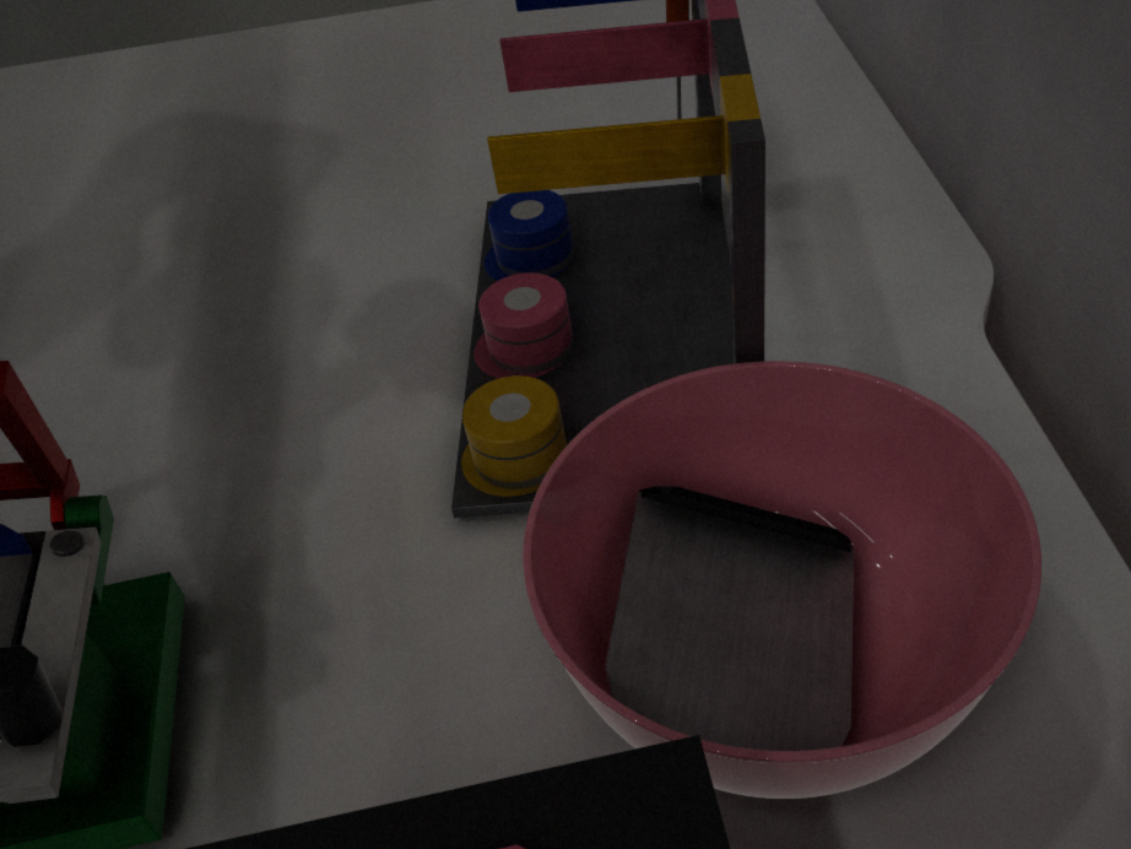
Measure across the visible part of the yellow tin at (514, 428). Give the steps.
Real size ≈ 4.5 cm
Endpoints: (502, 378), (529, 487)
Size in the image = √((529 - 502)² + (487 - 378)²) = 112 px
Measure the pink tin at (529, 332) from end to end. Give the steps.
Real size ≈ 4.6 cm
Endpoints: (516, 273), (538, 372)
Size in the image = √((538 - 516)² + (372 - 273)²) = 101 px
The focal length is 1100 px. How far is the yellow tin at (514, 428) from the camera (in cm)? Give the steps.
Depth = focal length × real size / size in the image = 1100 × 4.5 / 112 = 44.2 cm
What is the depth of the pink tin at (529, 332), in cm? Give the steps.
Depth = focal length × real size / size in the image = 1100 × 4.6 / 101 = 50.1 cm
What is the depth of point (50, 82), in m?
0.743
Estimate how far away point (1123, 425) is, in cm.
43.0
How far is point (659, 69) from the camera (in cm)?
39.9
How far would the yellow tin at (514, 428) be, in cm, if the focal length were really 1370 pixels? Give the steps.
Depth = focal length × real size / size in the image = 1370 × 4.5 / 112 = 55.0 cm
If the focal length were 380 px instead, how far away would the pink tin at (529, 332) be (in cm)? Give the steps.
Depth = focal length × real size / size in the image = 380 × 4.6 / 101 = 17.3 cm
